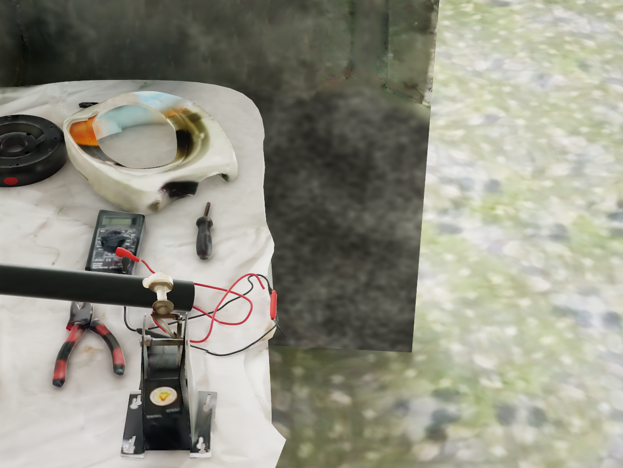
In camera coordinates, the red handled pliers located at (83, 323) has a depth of 1.9 m.
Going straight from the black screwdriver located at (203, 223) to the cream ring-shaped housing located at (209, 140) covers 0.2 m.
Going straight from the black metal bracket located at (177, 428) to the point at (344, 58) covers 1.0 m.
